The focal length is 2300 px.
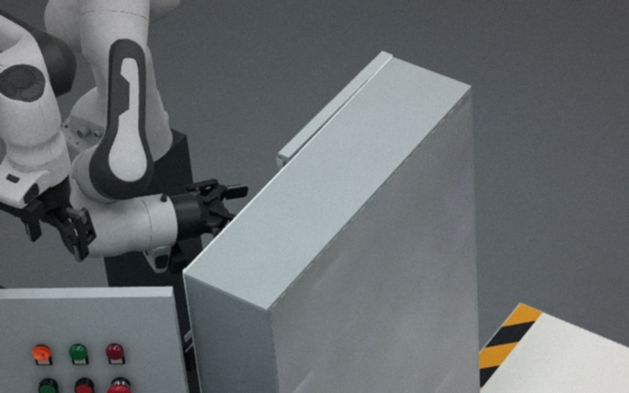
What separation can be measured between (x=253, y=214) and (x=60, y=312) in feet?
1.126

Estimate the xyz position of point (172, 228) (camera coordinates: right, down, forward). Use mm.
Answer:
(-229, 51, 3699)

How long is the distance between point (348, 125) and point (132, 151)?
385mm

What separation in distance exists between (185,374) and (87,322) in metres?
0.194

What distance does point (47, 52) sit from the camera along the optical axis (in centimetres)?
338.1

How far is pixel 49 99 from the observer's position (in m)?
3.291

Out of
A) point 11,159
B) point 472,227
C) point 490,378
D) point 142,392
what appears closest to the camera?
point 11,159

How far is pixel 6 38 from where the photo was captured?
3.455 m

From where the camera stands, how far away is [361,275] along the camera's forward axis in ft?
12.184

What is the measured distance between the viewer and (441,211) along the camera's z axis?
389.5 cm

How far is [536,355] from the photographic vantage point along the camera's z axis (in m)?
4.470

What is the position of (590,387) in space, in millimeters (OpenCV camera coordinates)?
(528, 366, 4399)

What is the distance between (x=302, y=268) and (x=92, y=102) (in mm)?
940

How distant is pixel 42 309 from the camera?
3538mm

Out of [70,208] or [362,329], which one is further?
[362,329]

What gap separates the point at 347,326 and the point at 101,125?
0.807 metres

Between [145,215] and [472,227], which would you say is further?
[472,227]

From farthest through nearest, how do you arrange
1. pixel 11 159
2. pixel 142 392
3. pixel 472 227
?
1. pixel 472 227
2. pixel 142 392
3. pixel 11 159

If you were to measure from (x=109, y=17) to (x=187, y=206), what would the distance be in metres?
0.330

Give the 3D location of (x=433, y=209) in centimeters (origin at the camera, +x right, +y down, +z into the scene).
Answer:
(20.0, 2.1, 386.3)

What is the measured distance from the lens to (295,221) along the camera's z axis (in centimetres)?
360.9

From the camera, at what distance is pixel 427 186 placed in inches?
150.07

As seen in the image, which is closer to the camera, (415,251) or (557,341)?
(415,251)
